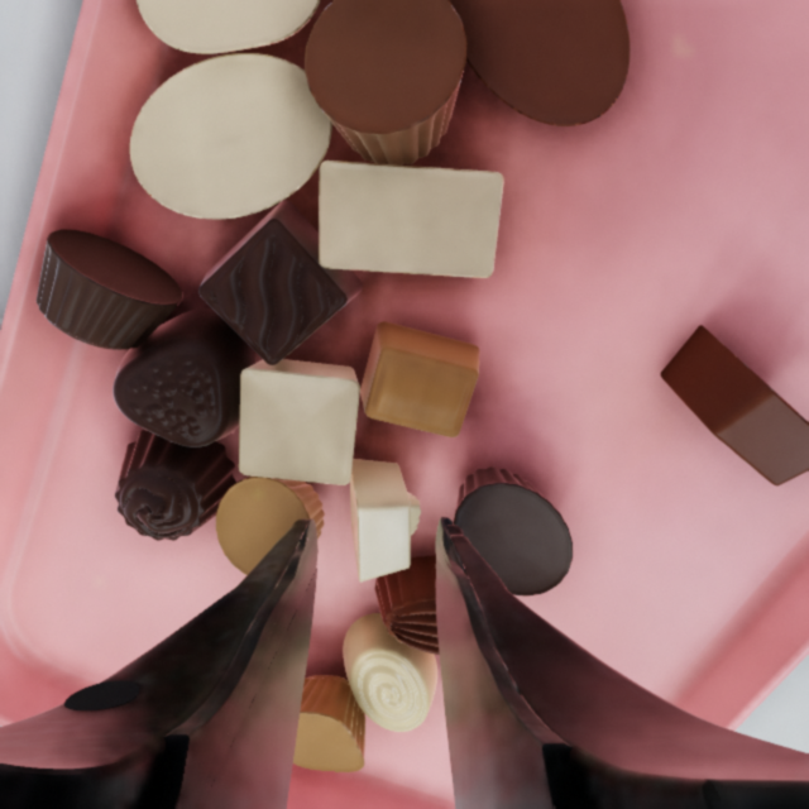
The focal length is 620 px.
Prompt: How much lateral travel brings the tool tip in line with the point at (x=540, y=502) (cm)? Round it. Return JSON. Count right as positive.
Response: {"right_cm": 4}

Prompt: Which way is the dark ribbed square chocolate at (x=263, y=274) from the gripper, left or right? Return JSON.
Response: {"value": "left"}

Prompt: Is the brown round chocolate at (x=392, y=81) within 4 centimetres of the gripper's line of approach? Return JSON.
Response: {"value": false}

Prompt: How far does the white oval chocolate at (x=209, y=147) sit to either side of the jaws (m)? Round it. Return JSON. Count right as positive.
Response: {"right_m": -0.03}

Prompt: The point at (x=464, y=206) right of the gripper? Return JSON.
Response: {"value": true}

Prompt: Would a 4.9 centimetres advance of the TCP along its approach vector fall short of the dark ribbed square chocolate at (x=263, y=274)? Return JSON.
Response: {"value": false}

